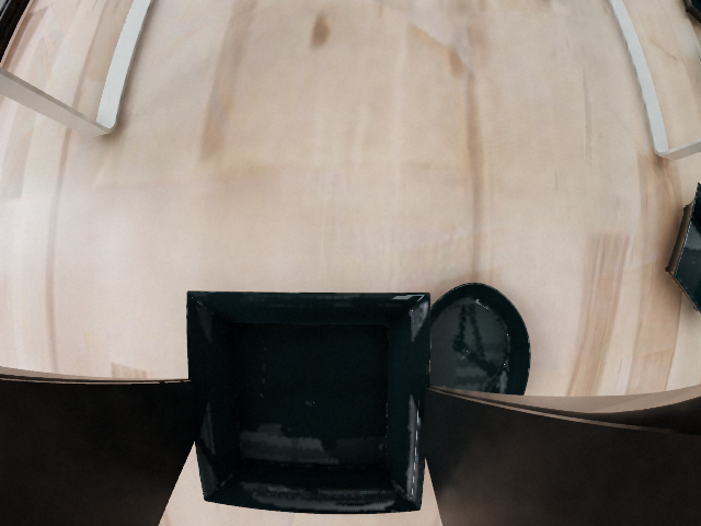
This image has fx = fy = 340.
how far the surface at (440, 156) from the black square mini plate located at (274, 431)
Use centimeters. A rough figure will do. Straight line: 12cm.
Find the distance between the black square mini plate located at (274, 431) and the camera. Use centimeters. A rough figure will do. Around 9cm.
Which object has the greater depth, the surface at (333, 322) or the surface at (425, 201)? The surface at (425, 201) sits farther back.
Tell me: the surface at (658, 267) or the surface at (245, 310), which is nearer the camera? The surface at (245, 310), it seems.
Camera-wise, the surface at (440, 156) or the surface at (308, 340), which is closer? The closer one is the surface at (308, 340).
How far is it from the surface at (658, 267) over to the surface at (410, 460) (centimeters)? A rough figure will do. Around 17cm, point to point.
